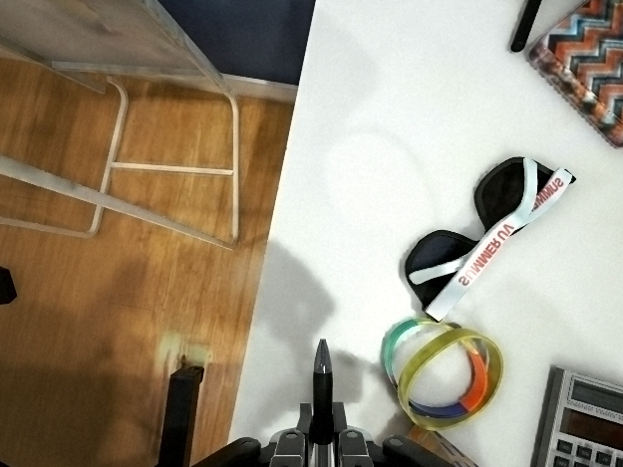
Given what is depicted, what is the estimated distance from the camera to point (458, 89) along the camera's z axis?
231 millimetres

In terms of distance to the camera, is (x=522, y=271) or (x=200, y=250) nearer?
(x=522, y=271)

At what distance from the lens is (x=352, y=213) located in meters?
0.22

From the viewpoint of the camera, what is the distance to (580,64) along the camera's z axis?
0.700ft

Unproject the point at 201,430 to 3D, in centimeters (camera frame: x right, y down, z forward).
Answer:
(-33.2, 60.7, 89.8)

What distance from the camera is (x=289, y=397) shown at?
0.676 ft

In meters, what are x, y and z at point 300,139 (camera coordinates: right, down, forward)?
(-0.007, -0.072, 0.231)

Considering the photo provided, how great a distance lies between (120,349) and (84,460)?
339 mm

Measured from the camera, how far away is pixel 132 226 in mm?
993

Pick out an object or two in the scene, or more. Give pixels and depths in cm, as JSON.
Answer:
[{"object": "coloured ring", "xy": [458, 411], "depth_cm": 19.0}, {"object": "black white eyewear", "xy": [427, 273], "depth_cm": 19.4}, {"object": "black pen", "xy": [319, 417], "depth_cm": 16.0}, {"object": "yellow wristband", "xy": [416, 359], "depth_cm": 18.4}]

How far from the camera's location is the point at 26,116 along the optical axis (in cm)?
106.1

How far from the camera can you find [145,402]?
916 millimetres

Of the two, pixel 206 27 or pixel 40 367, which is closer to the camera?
pixel 206 27

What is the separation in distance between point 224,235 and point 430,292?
85.5 cm

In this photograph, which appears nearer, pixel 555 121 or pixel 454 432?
pixel 454 432

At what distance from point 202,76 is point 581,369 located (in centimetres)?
95.9

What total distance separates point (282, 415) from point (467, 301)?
156 mm

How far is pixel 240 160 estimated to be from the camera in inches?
39.69
